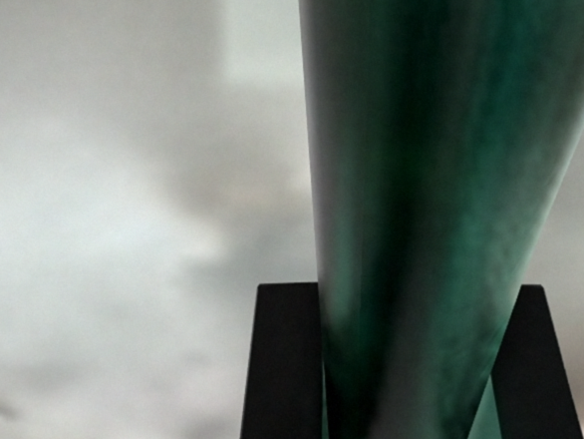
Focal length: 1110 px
What is the distance between the camera and point column 495, row 67? Roughly is fine. Say it as you would aloud.
five centimetres

Checking: how far is point column 573, row 405 from my camera right now? Roughly is fine. Say it as you would aloud.
nine centimetres

How far does the camera sit from point column 319, row 109? Roughly is fine. Say it as you would aloud.
six centimetres

Depth estimate for point column 496, row 398, please. Roughly is fine. Say it as you would aloud.
nine centimetres

Relative to the camera, is point column 406, row 224 nearer than point column 303, row 434? True or false?
true

Find the distance between point column 302, row 21 and the camera. Roughly is fine. Say it as you would aloud.
six centimetres

Estimate, in the real 3D scene, the distance from point column 303, row 434 to point column 573, row 405. Roughly is fine. Say it as you would aloud.
two centimetres

